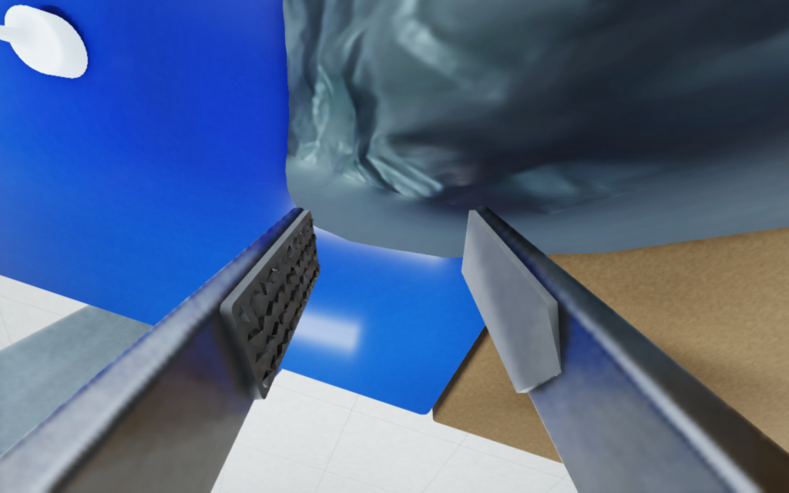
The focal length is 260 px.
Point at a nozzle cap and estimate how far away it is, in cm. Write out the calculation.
Position in the image: (33, 38)
Endpoints: (32, 68), (58, 17)
Size in the image = sqrt((58 - 32)**2 + (68 - 17)**2) = 57 px
True size ~ 3.4 cm
Distance = focal length * true size / size in the image = 260 * 3.4 / 57 = 15.5 cm
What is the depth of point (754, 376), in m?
0.214
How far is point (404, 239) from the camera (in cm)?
18.4
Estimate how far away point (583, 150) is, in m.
0.125
